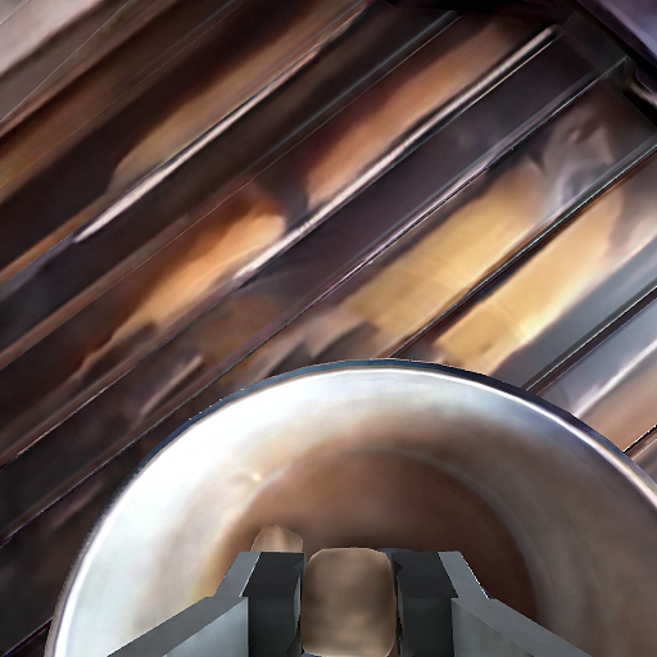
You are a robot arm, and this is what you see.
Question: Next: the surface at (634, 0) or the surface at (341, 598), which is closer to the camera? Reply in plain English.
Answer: Of the surface at (634, 0) and the surface at (341, 598), the camera is closer to the surface at (341, 598).

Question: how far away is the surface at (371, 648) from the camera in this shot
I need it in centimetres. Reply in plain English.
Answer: The surface at (371, 648) is at a depth of 6.5 centimetres.

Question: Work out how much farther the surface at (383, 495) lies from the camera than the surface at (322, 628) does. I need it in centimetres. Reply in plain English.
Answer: Compared with the surface at (322, 628), the surface at (383, 495) is farther from the lens by 6.5 centimetres.

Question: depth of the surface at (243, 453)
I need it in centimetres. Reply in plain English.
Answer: The surface at (243, 453) sits 12.4 centimetres from the camera.

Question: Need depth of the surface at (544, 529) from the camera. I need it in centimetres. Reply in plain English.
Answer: Looking through the camera, the surface at (544, 529) is about 12.1 centimetres away.

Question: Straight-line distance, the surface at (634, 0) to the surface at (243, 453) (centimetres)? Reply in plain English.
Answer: Going straight from the surface at (634, 0) to the surface at (243, 453) covers 24.8 centimetres.

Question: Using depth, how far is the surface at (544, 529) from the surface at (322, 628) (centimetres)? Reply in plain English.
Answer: The Euclidean distance from the surface at (544, 529) to the surface at (322, 628) measures 9.6 centimetres.

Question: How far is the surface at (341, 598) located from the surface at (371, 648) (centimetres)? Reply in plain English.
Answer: The Euclidean distance from the surface at (341, 598) to the surface at (371, 648) measures 1.0 centimetres.

